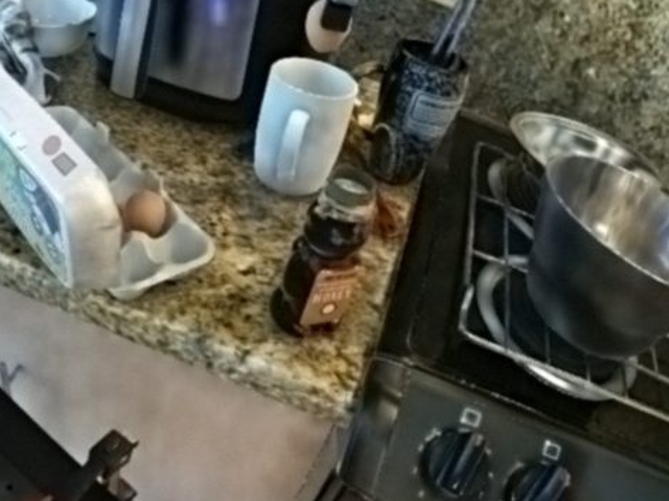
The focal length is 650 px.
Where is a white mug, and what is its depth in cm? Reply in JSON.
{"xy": [299, 92], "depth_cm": 57.3}
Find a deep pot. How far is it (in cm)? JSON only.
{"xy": [632, 251], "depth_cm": 56.5}
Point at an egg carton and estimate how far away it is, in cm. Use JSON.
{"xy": [67, 154], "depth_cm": 41.9}
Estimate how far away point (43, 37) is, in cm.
73.8
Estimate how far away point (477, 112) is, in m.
0.891
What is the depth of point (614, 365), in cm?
54.6
